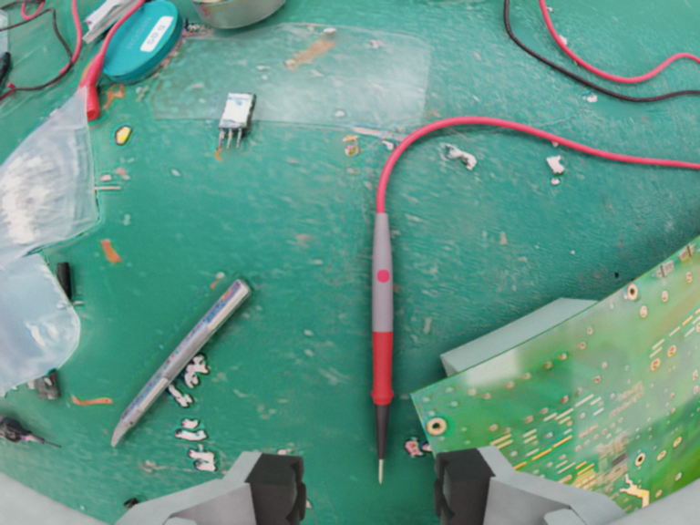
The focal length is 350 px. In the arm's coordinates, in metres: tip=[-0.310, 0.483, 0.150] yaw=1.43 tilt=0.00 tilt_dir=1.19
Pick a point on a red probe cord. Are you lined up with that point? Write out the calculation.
Red probe cord: pixel (380, 190)
Where the gripper would land: (366, 382)
Gap right in the picture ≈ 0.009 m
Gap up in the picture ≈ 0.091 m
Picture right, in the arm's axes = (cos(yaw), sin(yaw)) = (cos(1.43), sin(1.43)) = (0.140, 0.990)
Picture up, in the arm's axes = (-sin(yaw), cos(yaw)) = (-0.990, 0.140)
Move = gap right × picture right + gap up × picture up = 0.009 × (0.140, 0.990) + 0.091 × (-0.990, 0.140) = (-0.089, 0.022) m
Target = tip + move = (-0.310, 0.483) + (-0.089, 0.022) = (-0.399, 0.505) m
Length of the move = √((-0.089)² + 0.022²) = 0.092 m
Lined up (within 0.02 m)? 0.092 ≥ 0.02, so no
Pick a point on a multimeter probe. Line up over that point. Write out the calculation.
Multimeter probe: pixel (380, 364)
Where the gripper would land: (366, 382)
Gap right in the picture ≈ 0.007 m
Gap up in the picture ≈ 0.011 m
Picture right, in the arm's axes = (cos(yaw), sin(yaw)) = (cos(1.43), sin(1.43)) = (0.140, 0.990)
Picture up, in the arm's axes = (-sin(yaw), cos(yaw)) = (-0.990, 0.140)
Move = gap right × picture right + gap up × picture up = 0.007 × (0.140, 0.990) + 0.011 × (-0.990, 0.140) = (-0.010, 0.008) m
Target = tip + move = (-0.310, 0.483) + (-0.010, 0.008) = (-0.320, 0.491) m
Length of the move = √((-0.010)² + 0.008²) = 0.013 m
Lined up before the move (within 0.02 m)? 0.013 < 0.02, so yes
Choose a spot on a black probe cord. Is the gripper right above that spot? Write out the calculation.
Black probe cord: pixel (512, 37)
Where the gripper would land: (366, 382)
Gap right in the picture ≈ 0.097 m
Gap up in the picture ≈ 0.193 m
Picture right, in the arm's axes = (cos(yaw), sin(yaw)) = (cos(1.43), sin(1.43)) = (0.140, 0.990)
Picture up, in the arm's axes = (-sin(yaw), cos(yaw)) = (-0.990, 0.140)
Move = gap right × picture right + gap up × picture up = 0.097 × (0.140, 0.990) + 0.193 × (-0.990, 0.140) = (-0.177, 0.123) m
Target = tip + move = (-0.310, 0.483) + (-0.177, 0.123) = (-0.487, 0.606) m
Length of the move = √((-0.177)² + 0.123²) = 0.216 m
Lined up (within 0.02 m)? 0.216 ≥ 0.02, so no
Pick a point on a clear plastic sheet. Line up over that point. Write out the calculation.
Clear plastic sheet: pixel (363, 75)
Where the gripper would land: (366, 382)
Gap right in the picture ≈ 0.004 m
Gap up in the picture ≈ 0.158 m
Picture right, in the arm's axes = (cos(yaw), sin(yaw)) = (cos(1.43), sin(1.43)) = (0.140, 0.990)
Picture up, in the arm's axes = (-sin(yaw), cos(yaw)) = (-0.990, 0.140)
Move = gap right × picture right + gap up × picture up = 0.004 × (0.140, 0.990) + 0.158 × (-0.990, 0.140) = (-0.156, 0.026) m
Target = tip + move = (-0.310, 0.483) + (-0.156, 0.026) = (-0.466, 0.509) m
Length of the move = √((-0.156)² + 0.026²) = 0.158 m
Lined up before the move (within 0.02 m)? 0.158 ≥ 0.02, so no
